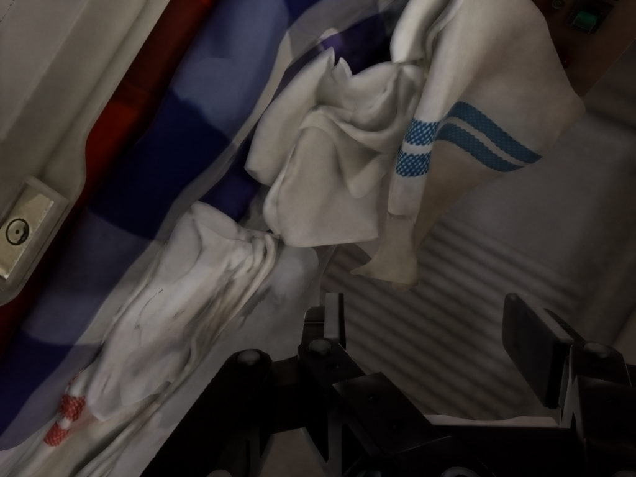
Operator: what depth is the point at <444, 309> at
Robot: 0.346 meters
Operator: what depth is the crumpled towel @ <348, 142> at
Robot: 0.237 meters
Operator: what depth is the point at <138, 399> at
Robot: 0.183 meters
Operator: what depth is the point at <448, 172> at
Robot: 0.264 meters
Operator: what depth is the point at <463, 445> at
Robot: 0.074 meters
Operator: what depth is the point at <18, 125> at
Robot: 0.088 meters
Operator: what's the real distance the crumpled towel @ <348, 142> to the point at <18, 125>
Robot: 0.169 meters
